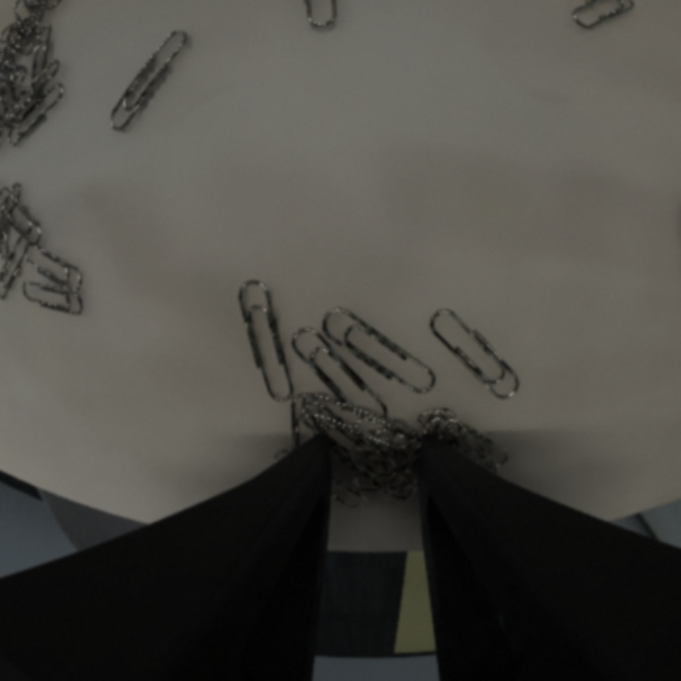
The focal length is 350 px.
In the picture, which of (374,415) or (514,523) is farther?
(374,415)

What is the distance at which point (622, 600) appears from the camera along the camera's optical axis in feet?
0.05

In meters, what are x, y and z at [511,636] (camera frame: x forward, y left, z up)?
(0.326, -0.228, -0.420)

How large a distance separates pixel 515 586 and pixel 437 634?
0.140 feet

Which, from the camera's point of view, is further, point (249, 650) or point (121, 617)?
point (249, 650)

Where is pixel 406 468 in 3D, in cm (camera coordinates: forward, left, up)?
(8.2, -1.6, -3.2)

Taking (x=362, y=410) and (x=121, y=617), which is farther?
(x=362, y=410)

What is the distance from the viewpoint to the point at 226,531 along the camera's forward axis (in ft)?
0.10

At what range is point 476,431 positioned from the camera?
0.08 m

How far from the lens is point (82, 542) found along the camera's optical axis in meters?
0.51

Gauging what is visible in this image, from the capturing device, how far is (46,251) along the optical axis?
0.07 metres

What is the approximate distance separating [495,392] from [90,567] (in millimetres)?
80

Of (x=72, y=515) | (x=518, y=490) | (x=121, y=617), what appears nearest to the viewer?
(x=121, y=617)

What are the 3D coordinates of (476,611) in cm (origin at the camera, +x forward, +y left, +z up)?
(4.8, -2.4, -5.1)

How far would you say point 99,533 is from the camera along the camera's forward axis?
1.615ft

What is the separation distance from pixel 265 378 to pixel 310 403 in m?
0.01

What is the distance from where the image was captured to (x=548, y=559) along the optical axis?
0.02m

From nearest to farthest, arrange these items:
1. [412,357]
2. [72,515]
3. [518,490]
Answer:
1. [518,490]
2. [412,357]
3. [72,515]

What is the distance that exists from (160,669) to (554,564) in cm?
3.1

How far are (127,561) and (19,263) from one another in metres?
0.10

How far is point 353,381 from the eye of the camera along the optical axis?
0.08m

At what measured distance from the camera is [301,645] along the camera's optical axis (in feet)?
0.15
